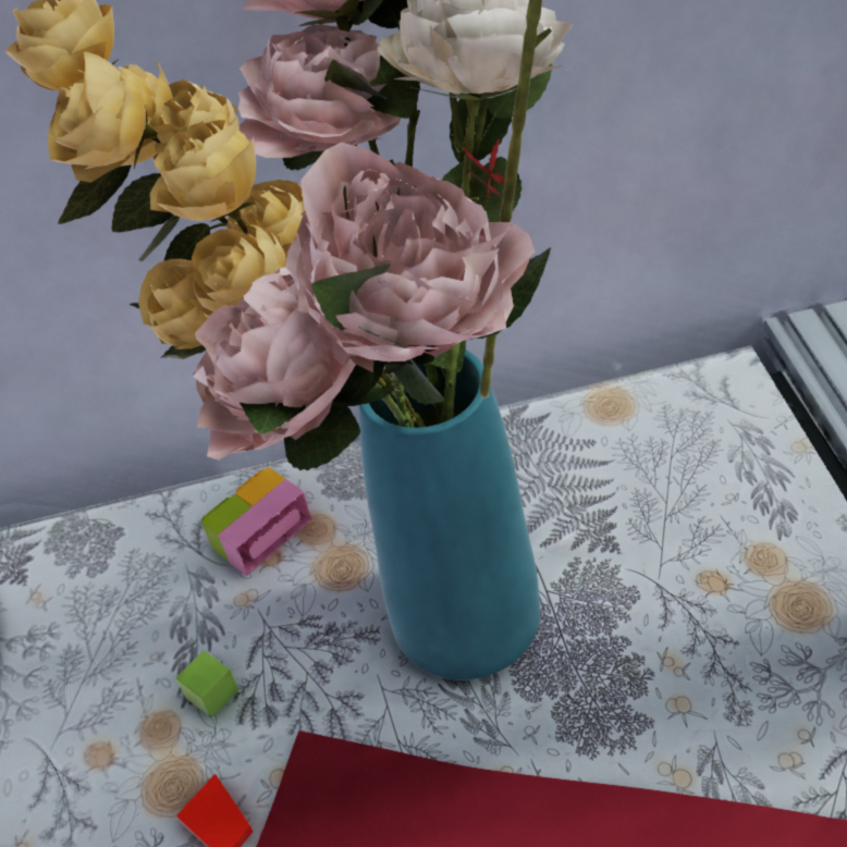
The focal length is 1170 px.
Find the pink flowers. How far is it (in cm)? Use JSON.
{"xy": [358, 297], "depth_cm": 40.3}
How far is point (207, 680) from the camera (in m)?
0.733
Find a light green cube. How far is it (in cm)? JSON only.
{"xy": [212, 682], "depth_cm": 73.2}
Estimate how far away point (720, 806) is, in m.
0.657
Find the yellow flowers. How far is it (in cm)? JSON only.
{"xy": [175, 133], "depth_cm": 49.7}
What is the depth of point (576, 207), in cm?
82.4
